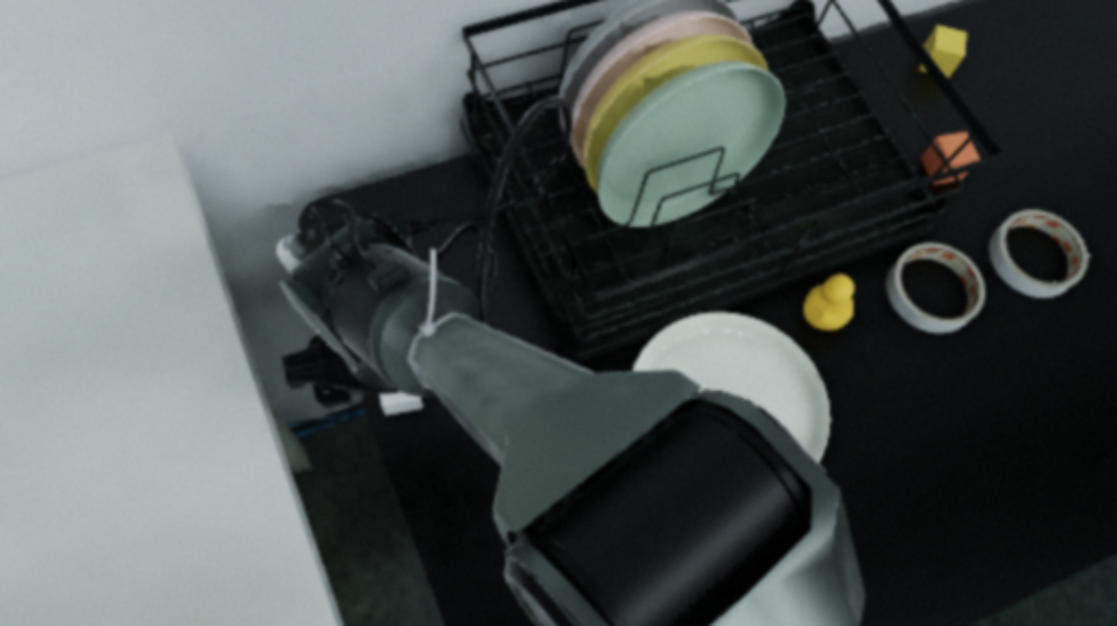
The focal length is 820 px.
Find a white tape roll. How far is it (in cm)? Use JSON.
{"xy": [999, 240], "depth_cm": 82.3}
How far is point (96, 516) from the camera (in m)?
0.585
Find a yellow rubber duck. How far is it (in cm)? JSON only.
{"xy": [837, 296], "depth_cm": 76.5}
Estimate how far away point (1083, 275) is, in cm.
83.9
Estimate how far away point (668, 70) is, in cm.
69.3
